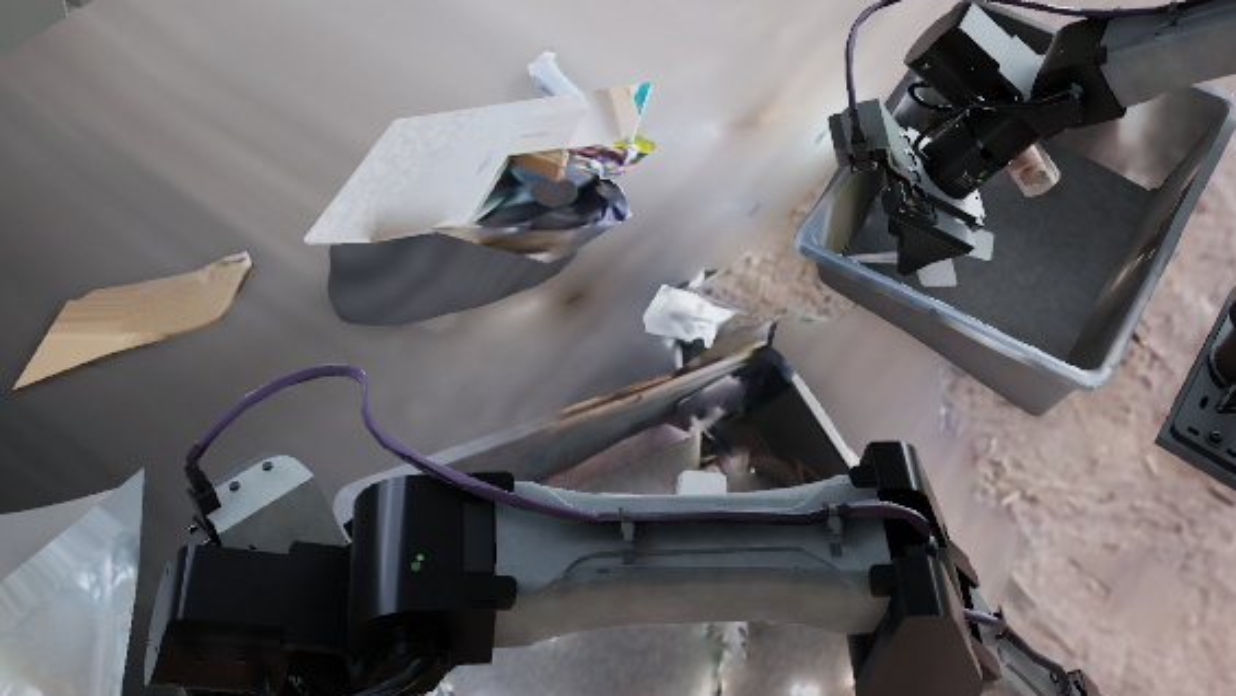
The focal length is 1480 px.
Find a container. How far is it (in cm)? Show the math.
Pixel: (534, 211)
Edge pixels: (334, 310), (613, 181)
Span in the image = √((613 - 334)² + (310 - 181)²) = 307 px
Physical span ≈ 25.4 cm
Depth = focal length × physical span / span in the image = 1480 × 25.4 / 307 = 122.4 cm
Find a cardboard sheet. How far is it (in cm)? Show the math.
Pixel: (154, 311)
Edge pixels: (41, 343), (246, 277)
Span in the image = √((246 - 41)² + (343 - 277)²) = 215 px
Physical span ≈ 16.5 cm
Depth = focal length × physical span / span in the image = 1480 × 16.5 / 215 = 113.6 cm
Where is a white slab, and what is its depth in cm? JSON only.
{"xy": [414, 156], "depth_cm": 112.8}
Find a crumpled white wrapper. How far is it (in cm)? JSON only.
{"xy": [701, 311], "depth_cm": 126.9}
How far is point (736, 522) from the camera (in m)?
0.67
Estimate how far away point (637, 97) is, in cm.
114.6
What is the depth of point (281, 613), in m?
0.66
